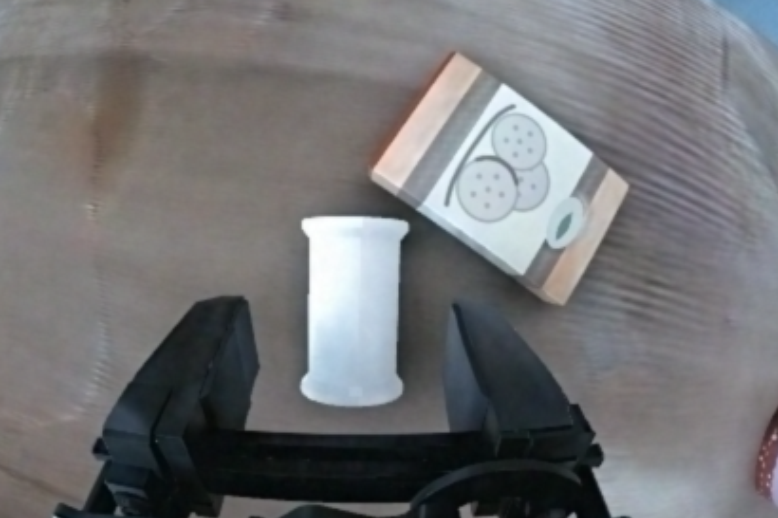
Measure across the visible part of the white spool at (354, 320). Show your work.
Real size: about 4.9 cm
Opposite edges: (354, 216), (354, 406)
Size in the image = 406 - 216 = 190 px
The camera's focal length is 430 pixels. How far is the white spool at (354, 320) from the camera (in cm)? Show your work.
Distance = focal length * real size / size in the image = 430 * 4.9 / 190 = 11.1 cm
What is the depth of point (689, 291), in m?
0.14
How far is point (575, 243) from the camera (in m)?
0.12
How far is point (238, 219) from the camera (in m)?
0.14
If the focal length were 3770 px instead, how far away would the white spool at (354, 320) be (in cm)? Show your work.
Distance = focal length * real size / size in the image = 3770 * 4.9 / 190 = 97.2 cm
